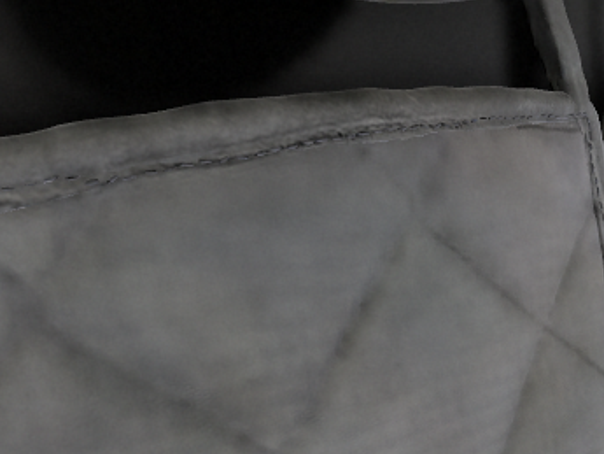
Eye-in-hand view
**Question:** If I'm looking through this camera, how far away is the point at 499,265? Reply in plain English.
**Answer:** The picture puts the point at 499,265 at a depth of 130 millimeters.

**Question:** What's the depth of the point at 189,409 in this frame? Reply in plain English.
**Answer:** The point at 189,409 is at a depth of 94 millimeters.

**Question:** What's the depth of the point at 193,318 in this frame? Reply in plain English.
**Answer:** From the viewpoint of this photo, the point at 193,318 is 92 millimeters away.

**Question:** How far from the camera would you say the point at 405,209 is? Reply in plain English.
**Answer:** The camera sees the point at 405,209 at a depth of 116 millimeters.

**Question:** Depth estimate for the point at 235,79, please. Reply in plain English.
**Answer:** Looking through the camera, the point at 235,79 is about 107 millimeters away.

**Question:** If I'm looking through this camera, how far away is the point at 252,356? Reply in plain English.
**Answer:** In this image, the depth of the point at 252,356 is roughly 98 millimeters.

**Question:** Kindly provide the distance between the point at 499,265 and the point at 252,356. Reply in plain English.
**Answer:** Measured point to point, the point at 499,265 and the point at 252,356 are 62 millimeters apart.

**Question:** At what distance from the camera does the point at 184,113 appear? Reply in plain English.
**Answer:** Seen from the camera, the point at 184,113 lies at a depth of 93 millimeters.

